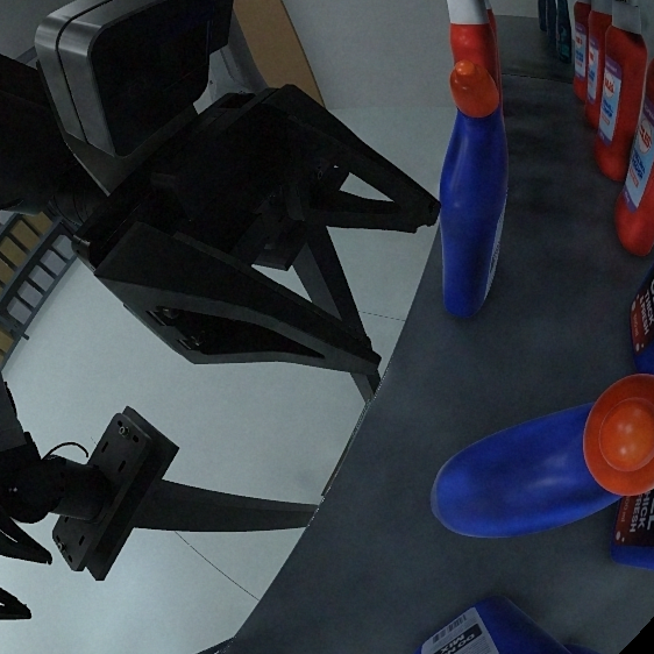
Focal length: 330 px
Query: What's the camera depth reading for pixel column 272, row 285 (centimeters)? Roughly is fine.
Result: approximately 9 centimeters
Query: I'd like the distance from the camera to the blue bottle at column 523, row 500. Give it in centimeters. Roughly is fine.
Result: approximately 9 centimeters
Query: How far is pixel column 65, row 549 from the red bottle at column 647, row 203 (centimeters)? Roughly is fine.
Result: approximately 73 centimeters
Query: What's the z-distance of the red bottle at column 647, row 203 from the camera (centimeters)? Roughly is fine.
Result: approximately 22 centimeters
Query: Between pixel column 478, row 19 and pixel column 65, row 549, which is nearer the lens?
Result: pixel column 478, row 19
